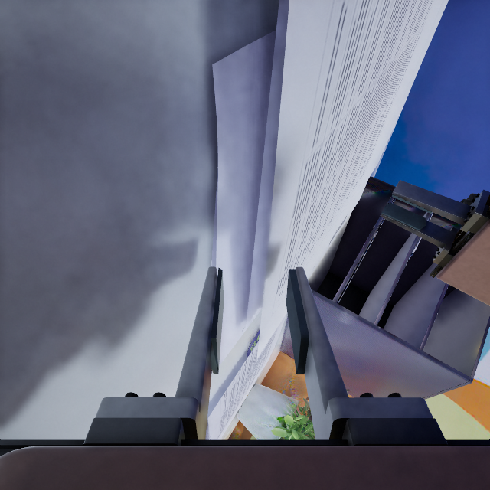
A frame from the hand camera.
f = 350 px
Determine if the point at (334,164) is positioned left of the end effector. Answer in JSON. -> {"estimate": false}
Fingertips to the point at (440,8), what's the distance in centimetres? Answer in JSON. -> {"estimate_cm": 26.0}
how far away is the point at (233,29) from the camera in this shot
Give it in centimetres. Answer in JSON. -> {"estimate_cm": 11.8}
